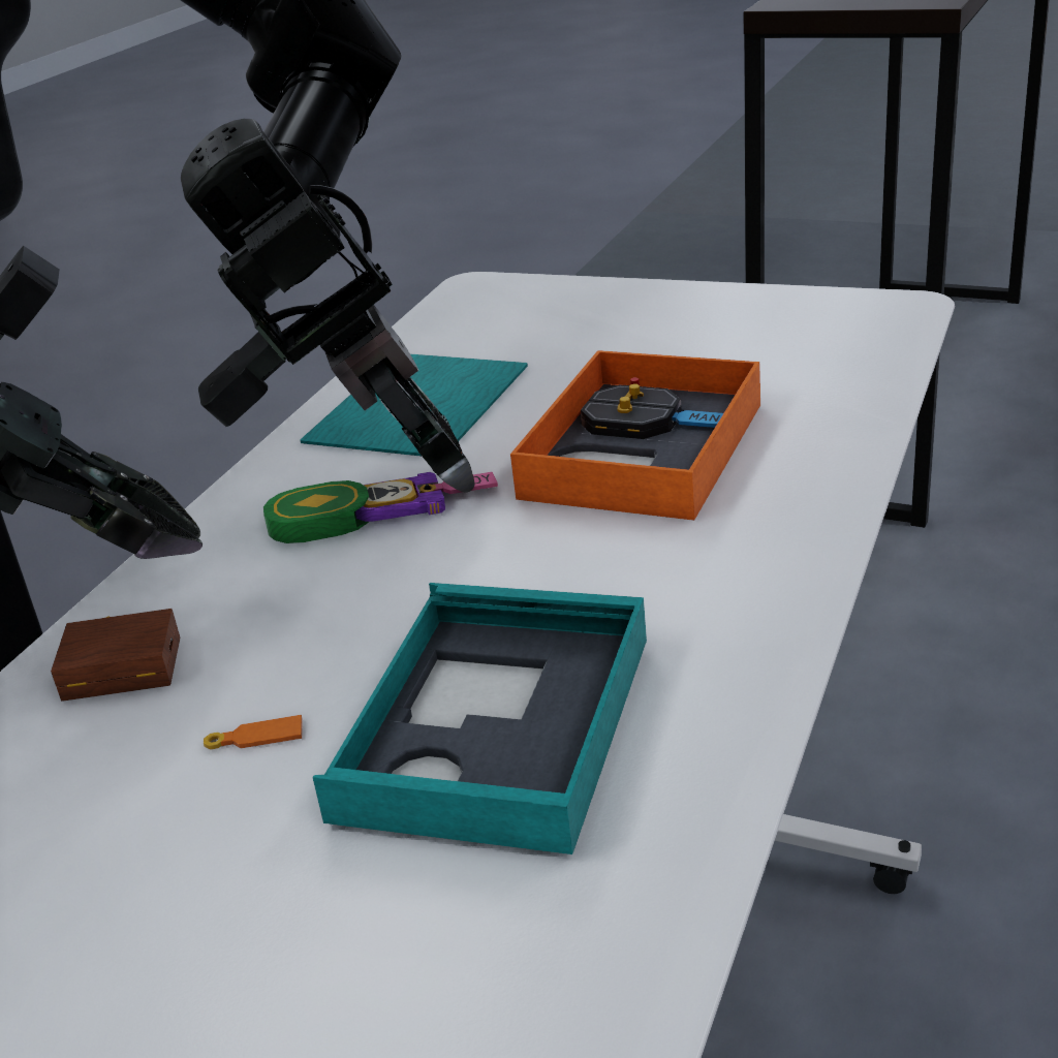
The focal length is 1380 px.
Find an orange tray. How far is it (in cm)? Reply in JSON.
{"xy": [684, 475], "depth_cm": 111.3}
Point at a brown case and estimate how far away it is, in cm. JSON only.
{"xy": [84, 653], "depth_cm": 100.5}
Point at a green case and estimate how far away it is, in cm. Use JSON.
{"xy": [294, 508], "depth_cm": 117.5}
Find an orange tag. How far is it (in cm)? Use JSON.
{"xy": [293, 725], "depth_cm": 94.6}
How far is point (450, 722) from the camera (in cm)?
93.1
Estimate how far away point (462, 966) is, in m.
0.754
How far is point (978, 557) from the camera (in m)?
2.452
